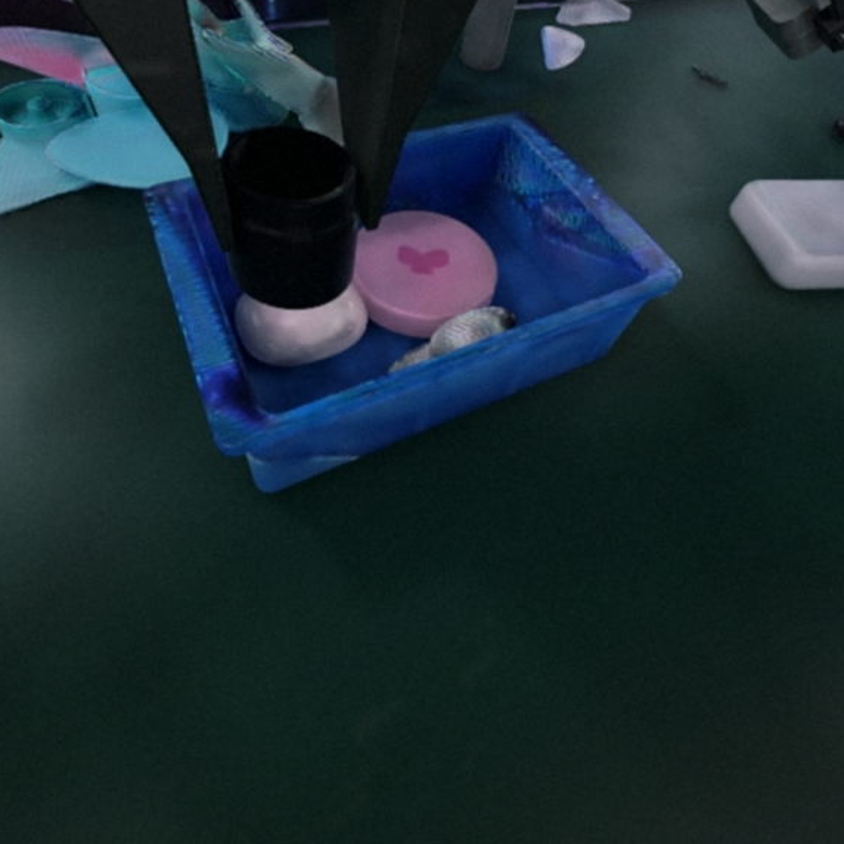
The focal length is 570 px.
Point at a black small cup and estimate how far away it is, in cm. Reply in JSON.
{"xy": [309, 170], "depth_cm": 16.4}
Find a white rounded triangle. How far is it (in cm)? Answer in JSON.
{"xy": [559, 45], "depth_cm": 46.6}
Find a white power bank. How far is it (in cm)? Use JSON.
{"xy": [801, 250], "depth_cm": 30.8}
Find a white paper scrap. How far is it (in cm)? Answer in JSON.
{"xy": [598, 9], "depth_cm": 50.1}
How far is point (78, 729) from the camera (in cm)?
17.8
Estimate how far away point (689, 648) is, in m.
0.210
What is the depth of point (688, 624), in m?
0.214
